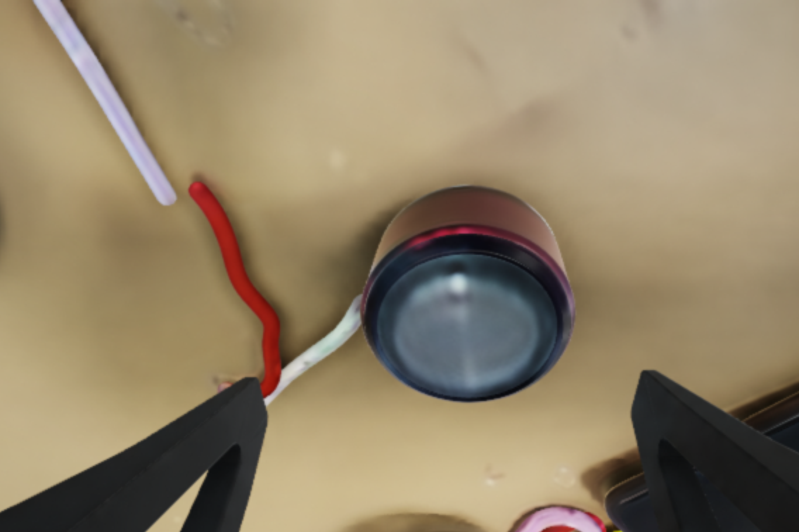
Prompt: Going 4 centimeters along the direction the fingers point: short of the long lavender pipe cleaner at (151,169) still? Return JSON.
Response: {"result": true}

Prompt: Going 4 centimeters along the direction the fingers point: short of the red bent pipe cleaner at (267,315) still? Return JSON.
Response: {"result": true}

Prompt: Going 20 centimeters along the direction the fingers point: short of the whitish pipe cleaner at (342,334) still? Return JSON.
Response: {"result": false}

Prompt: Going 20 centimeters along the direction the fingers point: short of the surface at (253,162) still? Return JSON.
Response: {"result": false}

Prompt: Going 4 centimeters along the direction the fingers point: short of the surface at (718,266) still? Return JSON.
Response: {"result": true}

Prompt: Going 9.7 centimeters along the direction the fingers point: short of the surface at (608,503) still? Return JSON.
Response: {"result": false}

